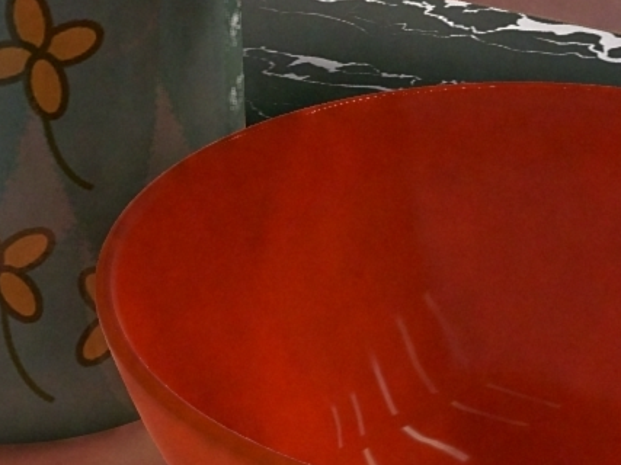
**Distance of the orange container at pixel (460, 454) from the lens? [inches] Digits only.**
10.6

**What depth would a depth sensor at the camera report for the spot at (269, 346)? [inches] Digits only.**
10.3

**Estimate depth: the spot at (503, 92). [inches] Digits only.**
10.8

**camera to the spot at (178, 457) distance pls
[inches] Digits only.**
8.0

